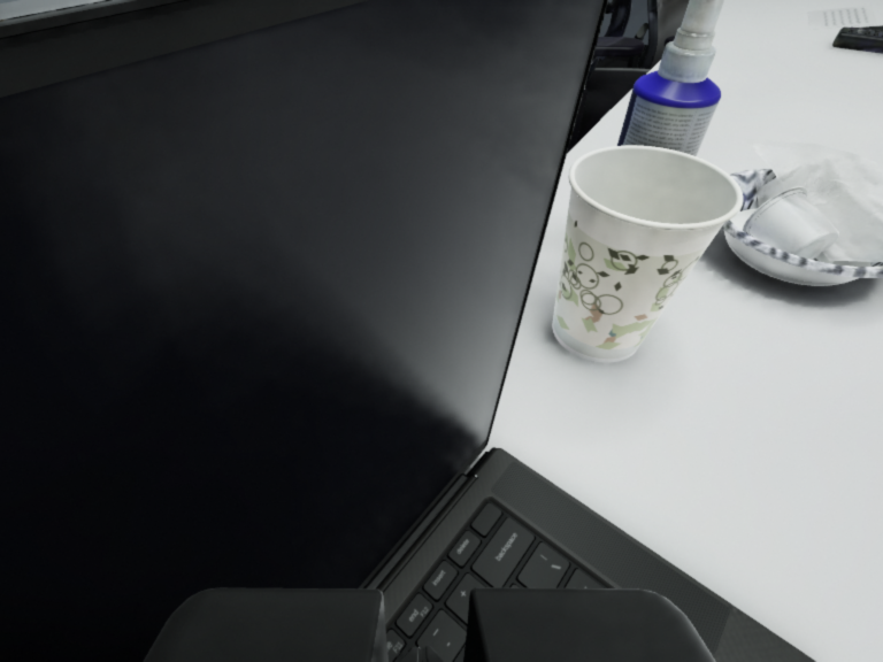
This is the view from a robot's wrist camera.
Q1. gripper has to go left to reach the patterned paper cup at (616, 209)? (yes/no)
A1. No.

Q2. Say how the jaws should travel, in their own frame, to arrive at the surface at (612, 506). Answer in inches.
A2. You'd move 4.0 inches right, 1.1 inches down and 4.3 inches forward.

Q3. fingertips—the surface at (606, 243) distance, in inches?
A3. That's about 8.2 inches.

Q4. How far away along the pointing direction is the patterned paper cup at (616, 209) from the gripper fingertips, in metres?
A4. 0.219 metres forward.

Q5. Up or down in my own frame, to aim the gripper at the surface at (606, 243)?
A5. For pointing at the surface at (606, 243), the required vertical shift in the gripper frame is up.

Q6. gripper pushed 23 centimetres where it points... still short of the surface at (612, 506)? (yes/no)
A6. No.

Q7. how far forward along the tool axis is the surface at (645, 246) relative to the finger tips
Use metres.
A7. I'd say 0.142 metres.

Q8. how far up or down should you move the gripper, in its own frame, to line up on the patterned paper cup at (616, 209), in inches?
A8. Shift 4.7 inches up.

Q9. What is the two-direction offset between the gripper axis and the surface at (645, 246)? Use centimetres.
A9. In the end effector's frame, pointing the fingers straight at the surface at (645, 246) calls for a shift of 11.5 centimetres right and 10.4 centimetres up.

